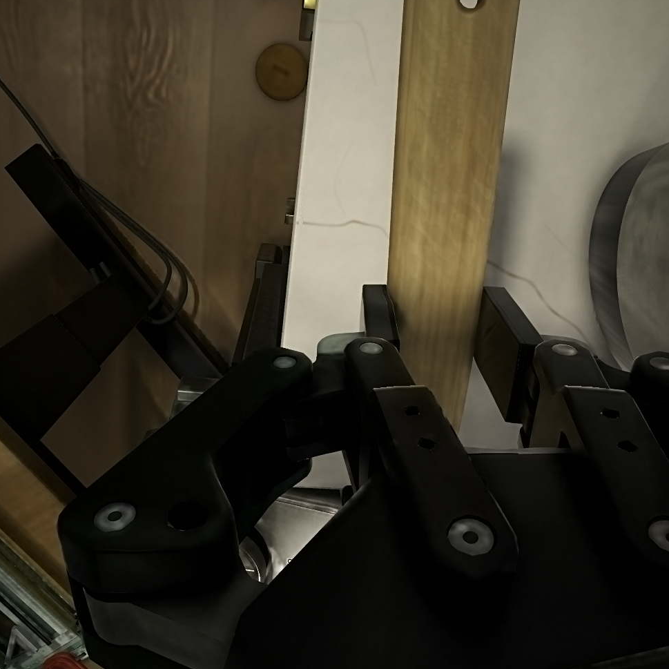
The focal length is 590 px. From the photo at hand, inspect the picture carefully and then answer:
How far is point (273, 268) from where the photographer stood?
0.962 meters

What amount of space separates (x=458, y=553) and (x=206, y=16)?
1.203 meters

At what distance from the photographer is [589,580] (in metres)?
0.075

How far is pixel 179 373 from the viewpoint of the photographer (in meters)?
1.181

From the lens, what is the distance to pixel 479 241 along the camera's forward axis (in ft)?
0.514

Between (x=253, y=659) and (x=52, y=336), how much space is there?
30.34 inches

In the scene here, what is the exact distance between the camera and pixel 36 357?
2.287ft

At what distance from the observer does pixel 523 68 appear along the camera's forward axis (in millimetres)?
287

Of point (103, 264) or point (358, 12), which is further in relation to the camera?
point (103, 264)

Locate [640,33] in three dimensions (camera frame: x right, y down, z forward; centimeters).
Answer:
(14.8, -14.5, 28.5)

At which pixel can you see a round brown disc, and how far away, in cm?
(282, 61), 110.4 cm

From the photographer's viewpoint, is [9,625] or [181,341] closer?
[9,625]

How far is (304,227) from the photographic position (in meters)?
0.304

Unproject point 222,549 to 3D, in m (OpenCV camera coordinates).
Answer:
(-0.015, 0.029, 0.079)

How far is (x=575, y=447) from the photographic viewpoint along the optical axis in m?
0.096

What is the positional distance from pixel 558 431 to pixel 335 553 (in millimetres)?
50

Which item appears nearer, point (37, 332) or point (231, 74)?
point (37, 332)

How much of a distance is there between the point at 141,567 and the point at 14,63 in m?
1.265
